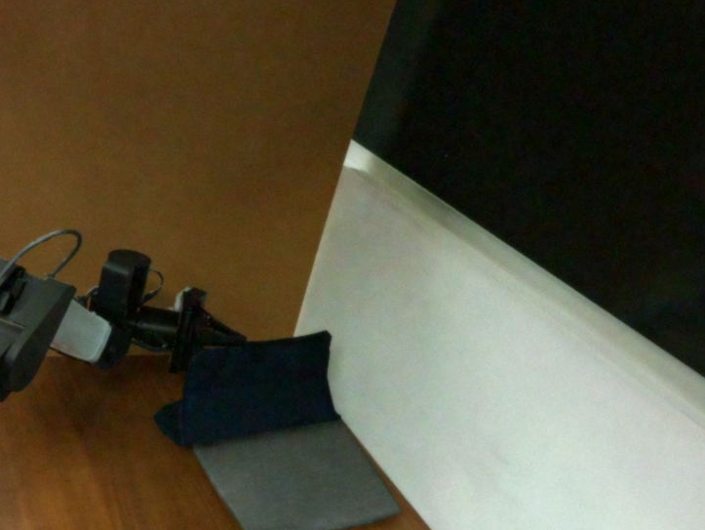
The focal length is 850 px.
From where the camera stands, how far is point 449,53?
1238mm

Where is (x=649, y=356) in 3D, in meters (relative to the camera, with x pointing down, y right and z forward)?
(0.098, 0.316, 0.925)

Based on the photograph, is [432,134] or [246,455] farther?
[432,134]

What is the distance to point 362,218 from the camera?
4.400 feet

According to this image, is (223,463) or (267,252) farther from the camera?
(267,252)

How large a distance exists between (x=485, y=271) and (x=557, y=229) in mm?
107

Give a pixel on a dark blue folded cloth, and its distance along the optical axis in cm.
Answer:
(270,399), 123.5 cm

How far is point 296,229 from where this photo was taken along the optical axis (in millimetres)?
1410

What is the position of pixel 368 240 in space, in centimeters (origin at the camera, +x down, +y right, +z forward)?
(-3.8, 2.4, 132.5)

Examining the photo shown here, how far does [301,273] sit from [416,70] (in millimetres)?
392

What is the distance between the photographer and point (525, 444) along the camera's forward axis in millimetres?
1032

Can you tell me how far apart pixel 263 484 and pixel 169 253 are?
394mm

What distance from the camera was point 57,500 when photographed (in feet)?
3.322

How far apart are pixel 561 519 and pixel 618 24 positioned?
1.857 ft

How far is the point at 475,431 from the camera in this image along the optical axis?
1.106 m

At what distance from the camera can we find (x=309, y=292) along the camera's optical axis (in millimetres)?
1468

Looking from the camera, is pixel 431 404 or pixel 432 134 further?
pixel 432 134

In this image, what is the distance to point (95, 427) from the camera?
1164mm
